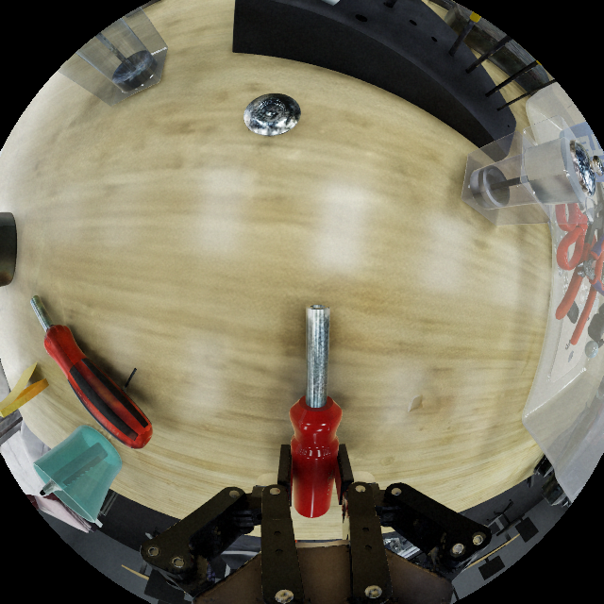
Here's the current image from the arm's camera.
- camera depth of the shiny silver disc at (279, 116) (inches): 3.8
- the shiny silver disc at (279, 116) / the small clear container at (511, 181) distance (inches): 4.8
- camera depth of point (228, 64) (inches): 3.4
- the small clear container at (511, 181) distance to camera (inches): 2.6
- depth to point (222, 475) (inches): 5.9
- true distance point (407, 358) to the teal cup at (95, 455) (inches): 10.7
